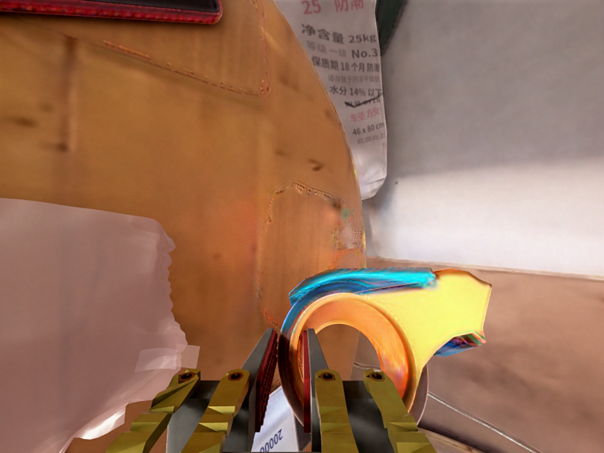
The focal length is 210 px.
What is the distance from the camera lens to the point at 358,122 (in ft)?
1.831

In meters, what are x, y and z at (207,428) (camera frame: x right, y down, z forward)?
(-0.027, 0.058, 0.060)

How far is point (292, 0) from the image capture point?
43.5 centimetres

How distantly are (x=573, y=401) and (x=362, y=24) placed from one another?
1.104m

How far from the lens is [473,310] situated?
0.143 meters

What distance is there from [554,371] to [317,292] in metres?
0.822

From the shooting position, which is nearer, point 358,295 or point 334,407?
point 334,407

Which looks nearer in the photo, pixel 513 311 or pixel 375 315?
pixel 375 315

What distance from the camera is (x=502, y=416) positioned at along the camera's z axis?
2.294 ft

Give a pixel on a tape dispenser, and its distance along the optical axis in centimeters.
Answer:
(422, 297), 15.1 centimeters

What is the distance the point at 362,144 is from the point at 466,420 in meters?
1.122

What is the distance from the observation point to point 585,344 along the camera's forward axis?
476 mm

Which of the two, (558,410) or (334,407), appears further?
(558,410)

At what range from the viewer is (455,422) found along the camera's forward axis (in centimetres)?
85.2

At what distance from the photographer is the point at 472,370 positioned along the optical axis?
691 mm

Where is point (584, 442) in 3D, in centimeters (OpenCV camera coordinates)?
(78.6, 59.9, 57.3)

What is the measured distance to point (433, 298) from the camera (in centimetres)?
15.0

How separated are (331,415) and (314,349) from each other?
0.173 feet
